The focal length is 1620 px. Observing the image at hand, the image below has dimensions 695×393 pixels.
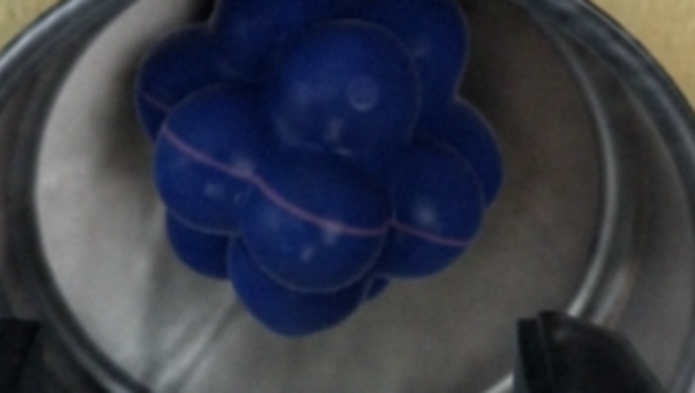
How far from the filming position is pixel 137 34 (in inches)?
8.13

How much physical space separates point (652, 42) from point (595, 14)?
4.0 centimetres

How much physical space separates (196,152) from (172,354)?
0.177 ft

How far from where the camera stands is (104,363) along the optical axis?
23.0 centimetres

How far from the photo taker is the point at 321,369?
0.23 meters

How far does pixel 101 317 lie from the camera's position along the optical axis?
226mm

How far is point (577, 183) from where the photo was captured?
8.64 inches

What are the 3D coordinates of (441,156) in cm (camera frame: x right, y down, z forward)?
(1.1, -0.5, 19.2)

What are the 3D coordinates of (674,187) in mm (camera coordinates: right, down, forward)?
(40, -1, 199)

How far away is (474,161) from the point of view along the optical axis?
20.1 cm

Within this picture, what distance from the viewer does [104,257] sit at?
22.2 cm

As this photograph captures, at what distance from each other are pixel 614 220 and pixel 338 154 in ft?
0.18

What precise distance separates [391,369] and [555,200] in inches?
1.36

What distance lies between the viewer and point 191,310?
0.23 m
